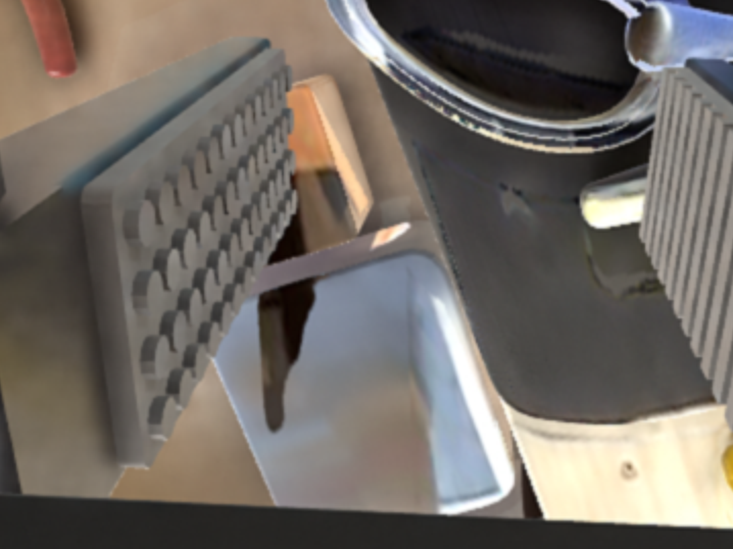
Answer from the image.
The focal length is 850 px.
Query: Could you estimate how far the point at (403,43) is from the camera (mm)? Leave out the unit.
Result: 179
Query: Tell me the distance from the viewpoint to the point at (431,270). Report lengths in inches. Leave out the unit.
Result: 9.4
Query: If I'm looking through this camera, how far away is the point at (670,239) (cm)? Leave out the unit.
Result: 9.1
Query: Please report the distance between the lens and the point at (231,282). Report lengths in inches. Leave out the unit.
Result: 3.4
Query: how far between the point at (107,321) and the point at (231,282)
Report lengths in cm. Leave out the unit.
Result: 2.6
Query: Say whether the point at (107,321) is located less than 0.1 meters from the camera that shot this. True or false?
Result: true
